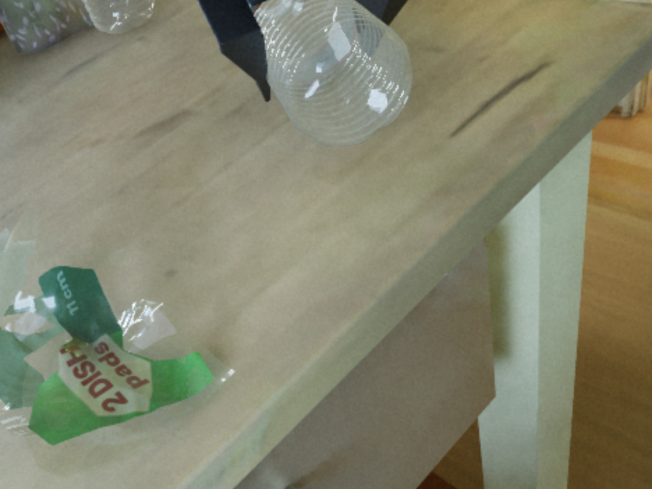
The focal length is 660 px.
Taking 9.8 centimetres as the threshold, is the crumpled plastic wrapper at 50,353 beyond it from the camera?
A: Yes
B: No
A

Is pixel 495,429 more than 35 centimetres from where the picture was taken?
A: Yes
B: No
A

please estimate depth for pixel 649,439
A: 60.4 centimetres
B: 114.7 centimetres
B

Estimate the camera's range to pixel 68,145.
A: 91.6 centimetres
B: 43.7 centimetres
B

